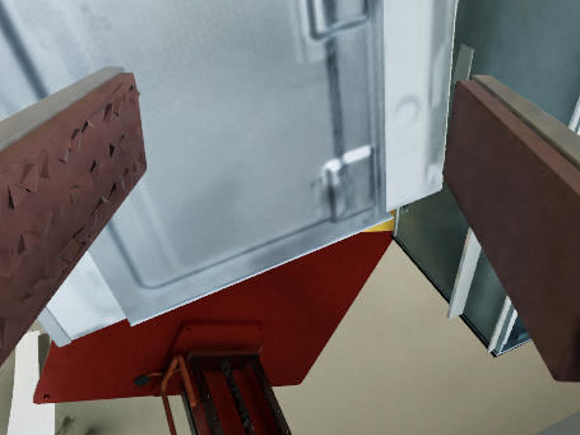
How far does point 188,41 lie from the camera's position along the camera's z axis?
14.0 centimetres

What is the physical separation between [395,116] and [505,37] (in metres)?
0.046

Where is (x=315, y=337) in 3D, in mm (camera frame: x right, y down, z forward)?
(56, 261, 1105)

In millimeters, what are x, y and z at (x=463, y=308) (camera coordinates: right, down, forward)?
(84, 44, 242)

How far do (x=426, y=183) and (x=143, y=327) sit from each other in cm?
75.9

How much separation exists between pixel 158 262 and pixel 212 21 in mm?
87

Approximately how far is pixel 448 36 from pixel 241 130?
0.082 meters

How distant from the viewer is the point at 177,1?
0.133 metres

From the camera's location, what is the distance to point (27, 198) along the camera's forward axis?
5.9 cm

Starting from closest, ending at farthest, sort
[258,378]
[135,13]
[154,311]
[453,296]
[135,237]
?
[135,13] < [135,237] < [154,311] < [453,296] < [258,378]

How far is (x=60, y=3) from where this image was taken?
0.405 feet

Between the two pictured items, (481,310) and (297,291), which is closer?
(481,310)

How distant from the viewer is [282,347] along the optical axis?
107.8 centimetres

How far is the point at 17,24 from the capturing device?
0.123 metres

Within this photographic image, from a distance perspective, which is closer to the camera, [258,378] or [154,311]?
[154,311]

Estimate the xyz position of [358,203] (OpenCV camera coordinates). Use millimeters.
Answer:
(28, -6, 205)

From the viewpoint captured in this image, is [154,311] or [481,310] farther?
[481,310]

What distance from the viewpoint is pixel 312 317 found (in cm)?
105.7

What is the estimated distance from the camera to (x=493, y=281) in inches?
8.64

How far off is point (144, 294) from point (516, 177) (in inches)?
6.20

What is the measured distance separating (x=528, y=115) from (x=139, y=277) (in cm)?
15.0

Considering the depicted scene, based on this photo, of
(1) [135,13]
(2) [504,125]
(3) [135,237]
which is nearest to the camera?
(2) [504,125]

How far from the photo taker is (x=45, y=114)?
67mm
